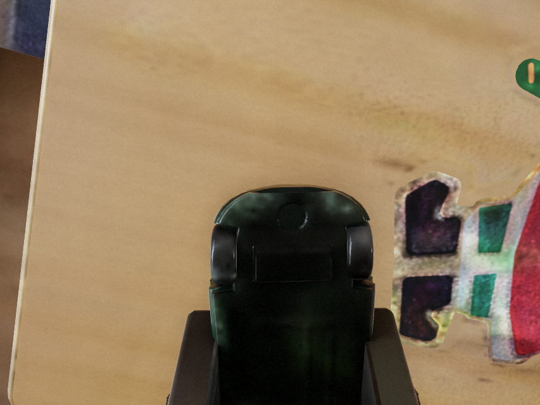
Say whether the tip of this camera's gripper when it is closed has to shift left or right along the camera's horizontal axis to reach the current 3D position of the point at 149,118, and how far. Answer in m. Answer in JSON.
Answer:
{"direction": "left", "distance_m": 0.031}

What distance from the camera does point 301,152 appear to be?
0.448 feet

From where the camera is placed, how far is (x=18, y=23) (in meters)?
0.644

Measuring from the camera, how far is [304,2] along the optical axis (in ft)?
0.400

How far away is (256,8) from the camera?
0.122 metres

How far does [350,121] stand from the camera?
0.437ft

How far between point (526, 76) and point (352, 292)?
0.067 meters

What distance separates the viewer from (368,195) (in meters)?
0.141

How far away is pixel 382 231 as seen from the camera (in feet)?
0.478

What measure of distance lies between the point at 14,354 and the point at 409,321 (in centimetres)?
10.8

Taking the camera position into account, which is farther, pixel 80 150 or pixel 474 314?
pixel 474 314

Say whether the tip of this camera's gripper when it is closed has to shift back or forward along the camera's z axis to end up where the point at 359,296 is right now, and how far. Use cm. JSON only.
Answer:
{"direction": "back", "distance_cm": 1.8}

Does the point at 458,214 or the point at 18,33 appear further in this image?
the point at 18,33

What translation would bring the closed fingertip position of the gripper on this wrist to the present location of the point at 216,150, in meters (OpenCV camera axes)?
(-0.017, -0.041, 0.019)

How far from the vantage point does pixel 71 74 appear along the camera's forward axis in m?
0.129

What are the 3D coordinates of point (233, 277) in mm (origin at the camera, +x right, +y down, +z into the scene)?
(-6, 12, 98)

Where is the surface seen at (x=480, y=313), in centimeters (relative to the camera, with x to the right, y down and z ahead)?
(5.6, 3.0, 15.7)

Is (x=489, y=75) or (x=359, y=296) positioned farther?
(x=489, y=75)

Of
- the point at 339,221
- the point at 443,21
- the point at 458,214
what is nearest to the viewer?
the point at 339,221

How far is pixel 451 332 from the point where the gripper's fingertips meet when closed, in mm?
62

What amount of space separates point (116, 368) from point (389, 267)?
3.17 inches

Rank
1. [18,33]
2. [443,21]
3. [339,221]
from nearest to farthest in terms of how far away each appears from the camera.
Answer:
[339,221]
[443,21]
[18,33]

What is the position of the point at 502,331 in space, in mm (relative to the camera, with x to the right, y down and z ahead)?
(63, 35, 159)

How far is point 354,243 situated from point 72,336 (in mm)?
97

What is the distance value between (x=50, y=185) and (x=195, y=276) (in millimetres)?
42

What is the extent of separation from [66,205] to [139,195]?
0.71 inches

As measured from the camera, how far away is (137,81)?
0.424ft
